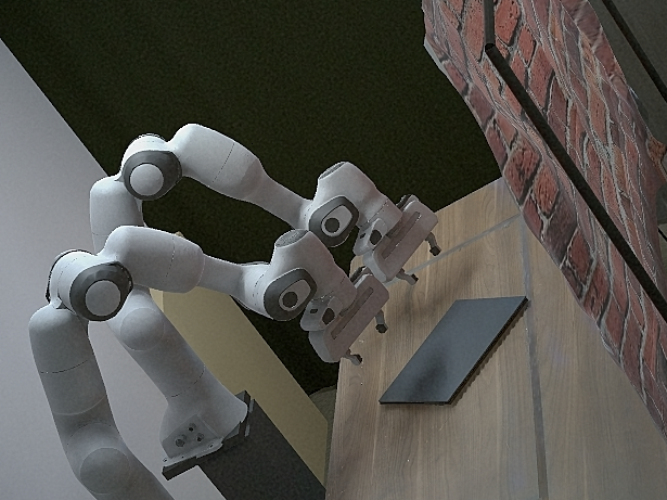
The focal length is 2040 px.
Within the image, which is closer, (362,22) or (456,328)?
(456,328)

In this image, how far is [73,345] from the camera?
3.768 meters

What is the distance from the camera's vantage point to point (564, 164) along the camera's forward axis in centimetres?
324.6

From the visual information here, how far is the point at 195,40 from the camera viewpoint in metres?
5.752

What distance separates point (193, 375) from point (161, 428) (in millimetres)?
166

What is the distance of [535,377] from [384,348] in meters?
0.533

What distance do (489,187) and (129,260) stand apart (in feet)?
3.753

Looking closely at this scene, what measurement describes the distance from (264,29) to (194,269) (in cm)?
198.7

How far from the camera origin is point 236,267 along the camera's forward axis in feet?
13.165

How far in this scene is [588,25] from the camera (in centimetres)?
447.6

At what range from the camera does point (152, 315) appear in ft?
13.824

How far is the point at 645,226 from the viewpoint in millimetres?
4053

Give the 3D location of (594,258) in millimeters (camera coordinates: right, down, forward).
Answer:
(426, 14, 3320)

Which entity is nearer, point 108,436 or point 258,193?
point 108,436

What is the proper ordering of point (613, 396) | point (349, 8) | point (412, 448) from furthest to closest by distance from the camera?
1. point (349, 8)
2. point (412, 448)
3. point (613, 396)

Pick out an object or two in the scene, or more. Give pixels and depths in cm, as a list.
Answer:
- laptop [444,361]: 408.7 cm

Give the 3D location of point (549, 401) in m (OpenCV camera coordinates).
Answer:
(0.399, 0.281, 3.767)

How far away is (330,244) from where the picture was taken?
4249 mm
